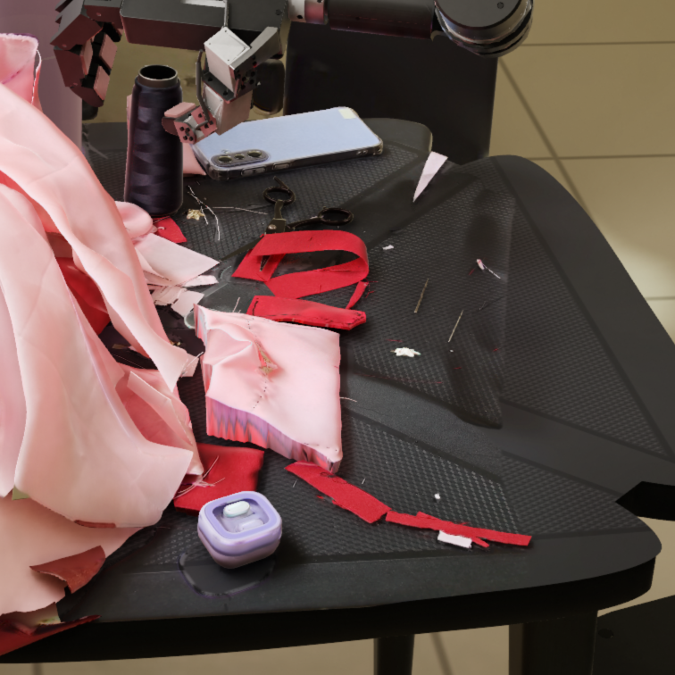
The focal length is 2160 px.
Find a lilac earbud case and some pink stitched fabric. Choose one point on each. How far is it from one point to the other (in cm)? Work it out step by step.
Lilac earbud case: pixel (241, 527), depth ≈ 144.6 cm
Pink stitched fabric: pixel (232, 366), depth ≈ 159.9 cm
Difference in the image plane ≈ 9.7 cm
Depth difference = 159.9 - 144.6 = 15.3 cm
Distance = √(difference in the image plane² + depth difference²) = √(9.7² + 15.3²) = 18.1 cm
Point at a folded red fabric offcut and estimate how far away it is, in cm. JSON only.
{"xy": [319, 283], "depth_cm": 178.7}
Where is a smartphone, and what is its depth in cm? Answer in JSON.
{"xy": [291, 136], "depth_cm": 200.4}
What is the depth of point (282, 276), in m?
1.794
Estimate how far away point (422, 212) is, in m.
1.905
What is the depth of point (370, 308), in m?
1.757
